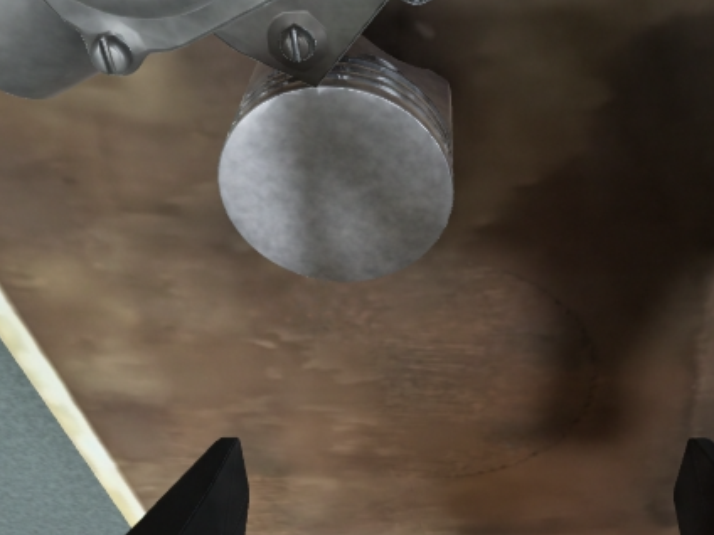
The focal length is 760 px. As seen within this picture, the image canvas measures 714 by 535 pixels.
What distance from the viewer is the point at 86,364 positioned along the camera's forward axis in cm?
27.1

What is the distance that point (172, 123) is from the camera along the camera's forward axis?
8.13 inches

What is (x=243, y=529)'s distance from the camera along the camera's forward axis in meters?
0.122

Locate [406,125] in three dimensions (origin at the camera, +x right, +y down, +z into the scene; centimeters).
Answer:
(1.0, -2.9, 15.5)

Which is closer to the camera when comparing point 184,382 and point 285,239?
point 285,239

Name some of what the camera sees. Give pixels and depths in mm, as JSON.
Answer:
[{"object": "piston", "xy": [293, 174], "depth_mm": 166}]

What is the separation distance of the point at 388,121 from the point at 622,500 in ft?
0.712

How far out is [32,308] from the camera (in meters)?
0.255

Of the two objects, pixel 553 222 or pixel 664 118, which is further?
pixel 553 222

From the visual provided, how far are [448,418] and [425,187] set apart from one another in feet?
0.440

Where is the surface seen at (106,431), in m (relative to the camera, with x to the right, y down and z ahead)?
(-0.094, 0.062, 0.295)

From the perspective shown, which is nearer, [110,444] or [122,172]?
[122,172]

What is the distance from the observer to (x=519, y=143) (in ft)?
0.659

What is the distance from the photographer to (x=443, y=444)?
286 mm

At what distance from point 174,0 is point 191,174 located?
0.113m

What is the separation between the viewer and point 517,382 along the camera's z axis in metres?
0.260

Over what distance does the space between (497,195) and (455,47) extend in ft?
0.148

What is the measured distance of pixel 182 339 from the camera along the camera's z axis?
0.259 meters
